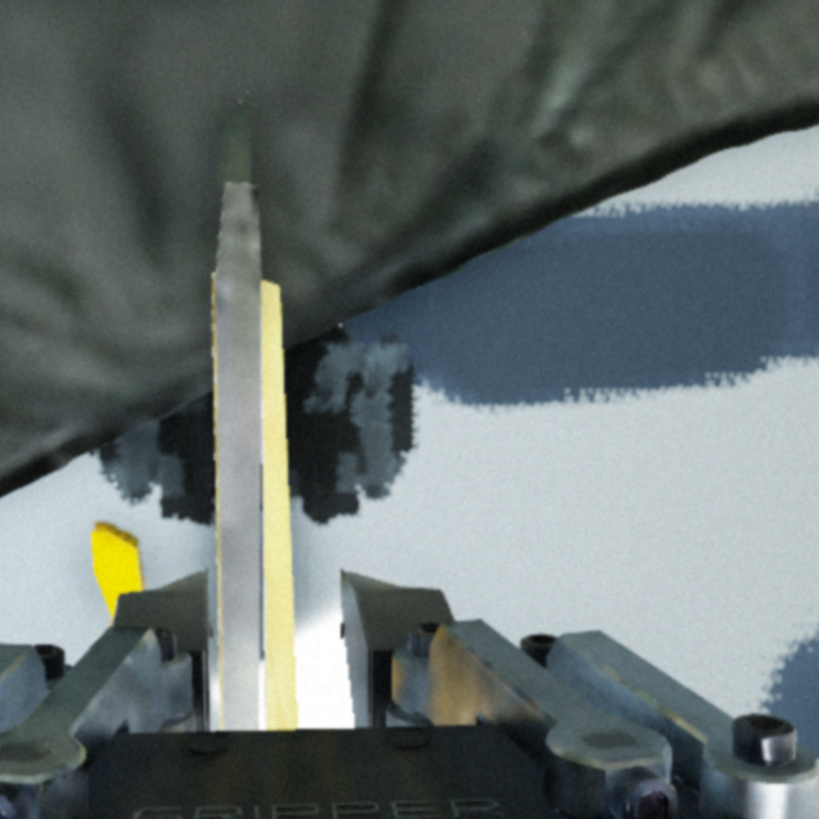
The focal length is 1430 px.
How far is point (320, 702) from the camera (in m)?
0.272
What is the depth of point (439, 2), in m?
0.245
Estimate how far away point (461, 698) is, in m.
0.155
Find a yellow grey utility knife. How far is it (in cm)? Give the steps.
Position in the image: (253, 551)
Opposite edges: (246, 96), (258, 707)
Span in pixels = sqrt((258 - 246)**2 + (707 - 96)**2) = 611 px
True span ~ 10.8 cm
Distance = focal length * true span / span in pixels = 1430 * 10.8 / 611 = 25.3 cm
